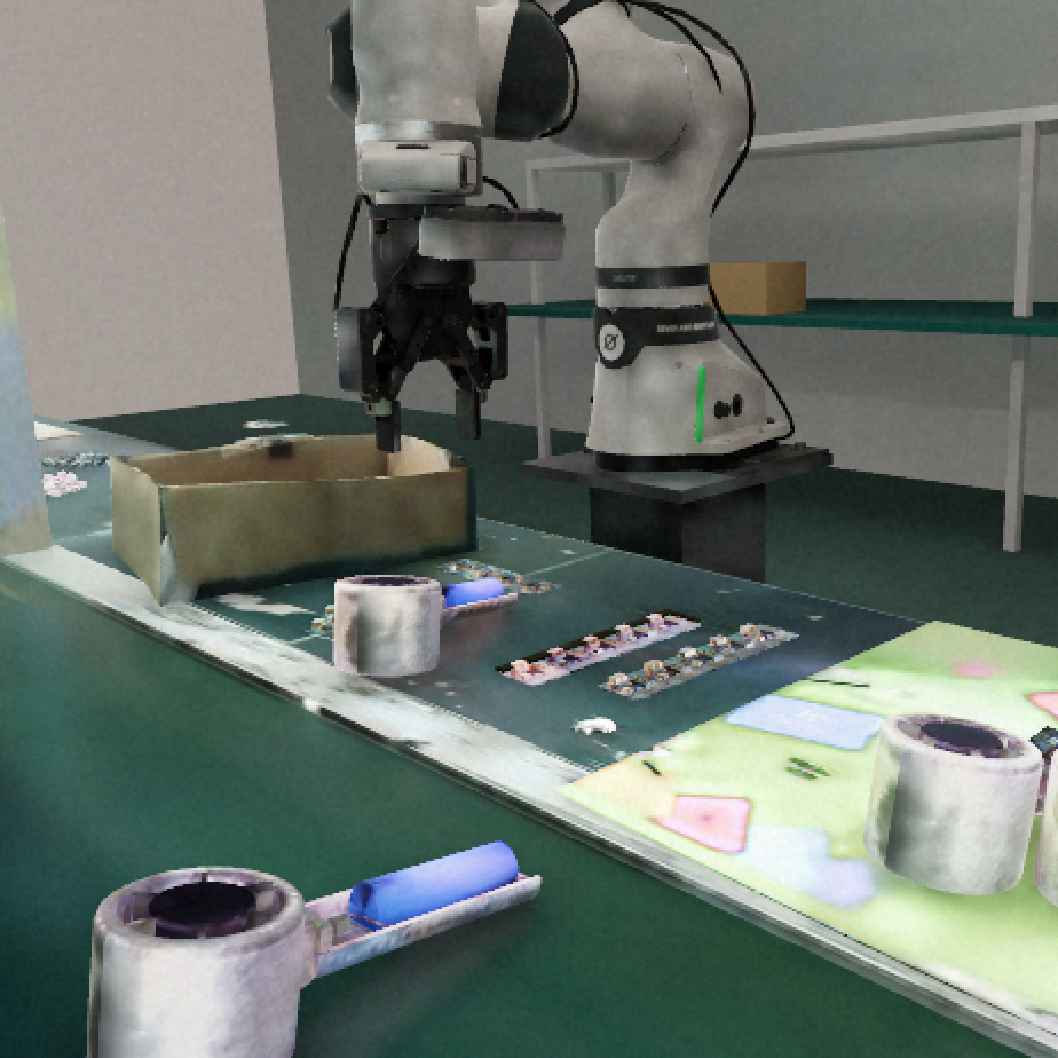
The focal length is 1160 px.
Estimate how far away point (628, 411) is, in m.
1.126
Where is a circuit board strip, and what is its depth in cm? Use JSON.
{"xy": [708, 660], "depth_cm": 68.4}
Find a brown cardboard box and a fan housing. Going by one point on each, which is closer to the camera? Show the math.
Brown cardboard box: pixel (376, 504), depth ≈ 89.3 cm
Fan housing: pixel (978, 793), depth ≈ 41.1 cm
Compare the depths: 41.1 < 89.3
Closer to the camera: fan housing
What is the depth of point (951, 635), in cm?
71.4
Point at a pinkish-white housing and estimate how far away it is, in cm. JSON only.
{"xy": [182, 999], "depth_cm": 32.4}
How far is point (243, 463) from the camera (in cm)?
101.8
